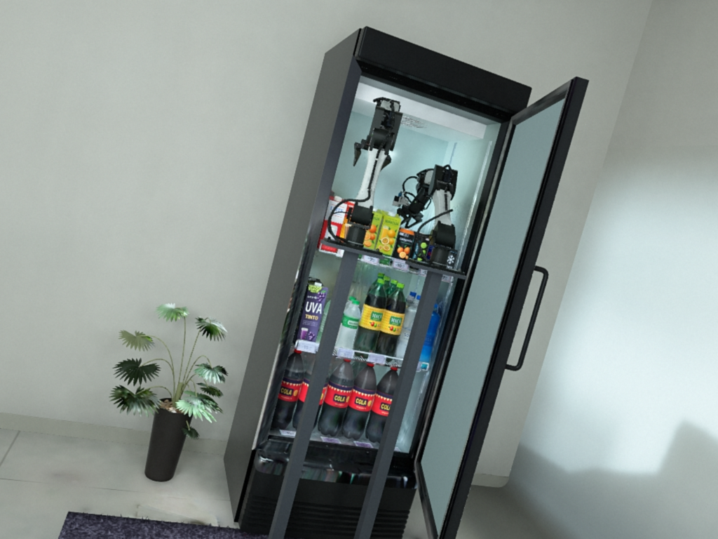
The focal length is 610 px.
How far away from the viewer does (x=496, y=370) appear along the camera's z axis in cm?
176.9

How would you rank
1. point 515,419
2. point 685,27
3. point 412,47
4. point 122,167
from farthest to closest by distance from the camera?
point 515,419
point 685,27
point 122,167
point 412,47

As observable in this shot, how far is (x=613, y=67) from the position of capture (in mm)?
3212

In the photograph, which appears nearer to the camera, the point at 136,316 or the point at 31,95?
the point at 31,95

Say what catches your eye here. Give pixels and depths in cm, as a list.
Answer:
- dark green soda bottles [366,335]: 242.4 cm
- cola bottle [342,392]: 247.1 cm
- glass fridge door [490,311]: 199.9 cm
- dark green soda bottle [385,348]: 245.7 cm
- potted palm plant [174,435]: 252.0 cm
- clear bottle [343,337]: 240.2 cm

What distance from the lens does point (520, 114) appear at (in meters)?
2.232

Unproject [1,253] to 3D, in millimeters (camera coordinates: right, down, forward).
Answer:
(-1490, -69, 2530)

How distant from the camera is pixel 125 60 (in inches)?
100.07

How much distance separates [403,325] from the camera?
2.497 meters

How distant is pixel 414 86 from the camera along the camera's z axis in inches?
89.03

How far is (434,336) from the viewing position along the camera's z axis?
2.524 meters

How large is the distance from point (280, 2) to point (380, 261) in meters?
1.253

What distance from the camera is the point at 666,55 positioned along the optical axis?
3.026m

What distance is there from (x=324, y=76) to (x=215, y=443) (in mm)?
1779

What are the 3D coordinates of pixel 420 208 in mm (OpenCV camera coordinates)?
(264, -261, 2618)

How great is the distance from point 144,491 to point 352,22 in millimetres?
2213

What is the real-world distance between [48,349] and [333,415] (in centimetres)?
128.4

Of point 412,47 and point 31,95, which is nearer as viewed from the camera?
point 412,47
